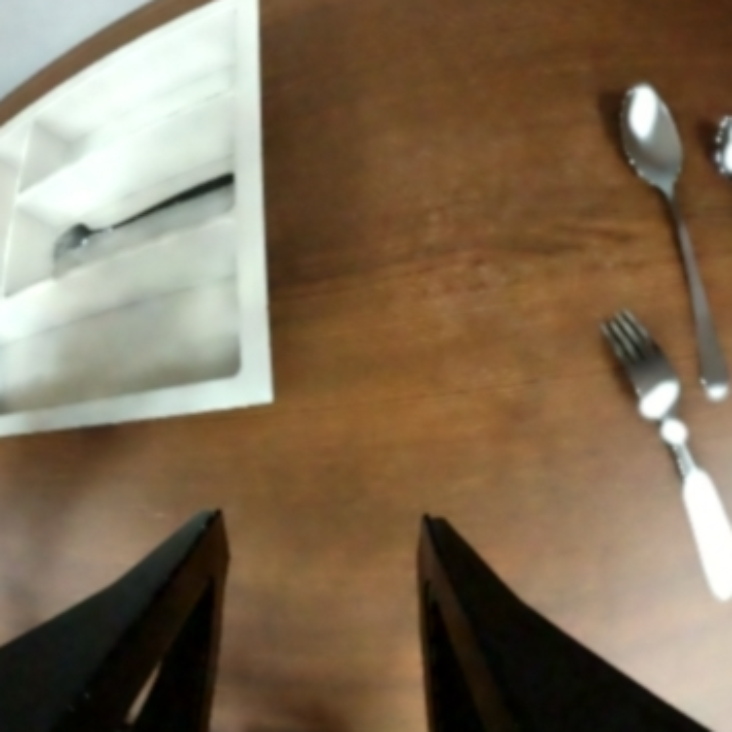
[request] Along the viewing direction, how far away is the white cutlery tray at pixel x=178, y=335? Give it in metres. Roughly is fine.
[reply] 0.32
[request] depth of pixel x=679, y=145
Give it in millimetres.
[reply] 242
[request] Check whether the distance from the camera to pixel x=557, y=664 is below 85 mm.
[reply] Yes
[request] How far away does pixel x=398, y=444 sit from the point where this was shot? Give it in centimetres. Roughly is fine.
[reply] 28
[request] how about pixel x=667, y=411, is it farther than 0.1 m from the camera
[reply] Yes
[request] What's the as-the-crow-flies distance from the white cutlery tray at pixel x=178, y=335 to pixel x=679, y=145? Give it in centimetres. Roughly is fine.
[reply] 36
